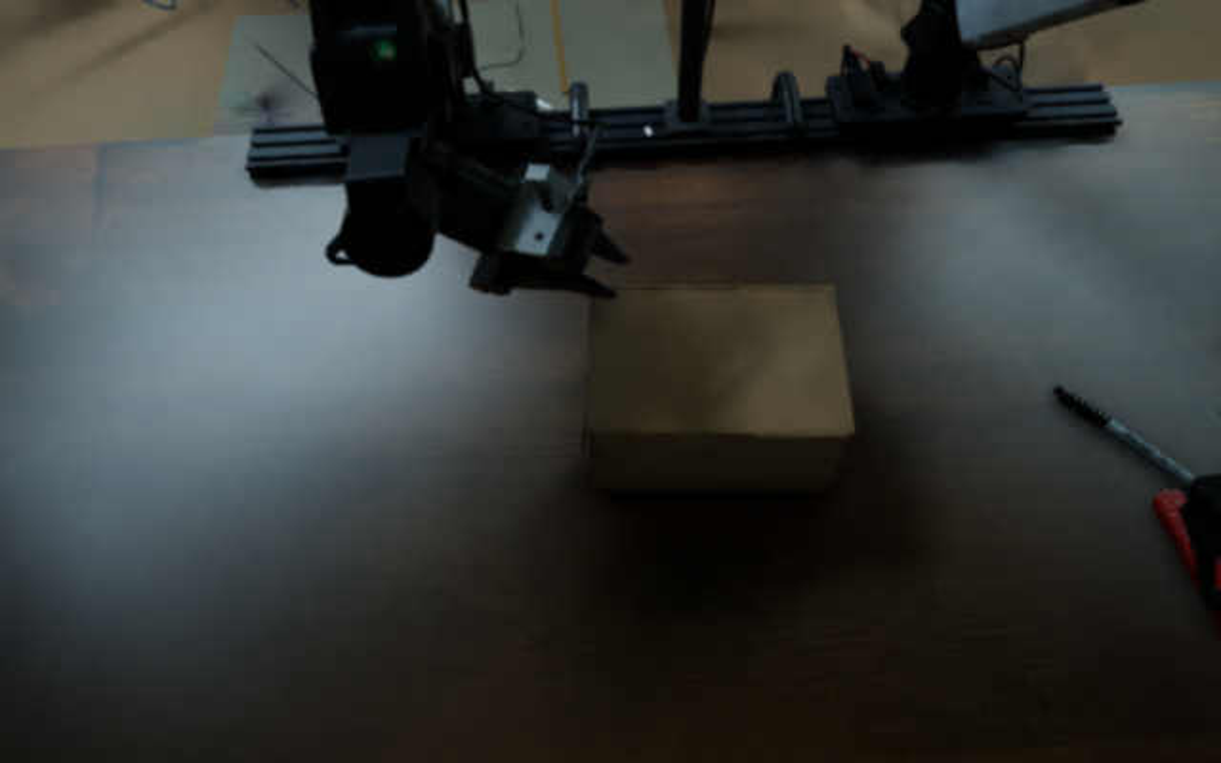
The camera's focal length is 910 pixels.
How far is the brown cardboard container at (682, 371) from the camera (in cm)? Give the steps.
Physical span ≈ 19.5 cm
Edges: (586, 388), (848, 388)
Span in the image = 848 - 586 = 262 px
Distance = focal length * physical span / span in the image = 910 * 19.5 / 262 = 67.7 cm
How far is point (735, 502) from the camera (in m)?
0.738
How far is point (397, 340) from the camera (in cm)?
82.6
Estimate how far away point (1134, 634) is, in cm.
67.8
